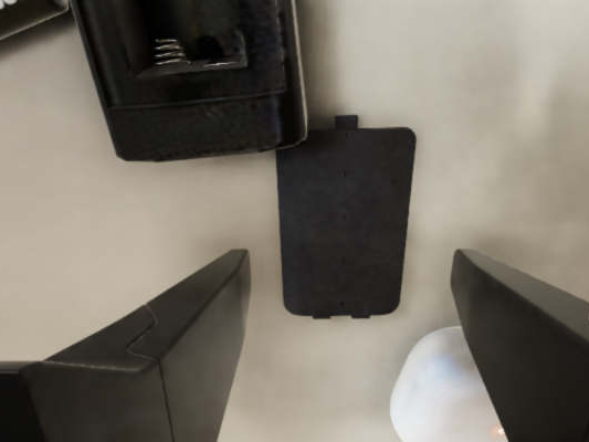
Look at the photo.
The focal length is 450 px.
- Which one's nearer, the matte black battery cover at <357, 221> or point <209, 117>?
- point <209, 117>
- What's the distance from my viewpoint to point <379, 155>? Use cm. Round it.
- approx. 11 cm
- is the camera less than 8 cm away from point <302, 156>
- no
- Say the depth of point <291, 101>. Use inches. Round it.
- approx. 4 in
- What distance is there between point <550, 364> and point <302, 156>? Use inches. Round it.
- approx. 3 in
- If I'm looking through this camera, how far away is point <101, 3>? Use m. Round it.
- approx. 0.08 m
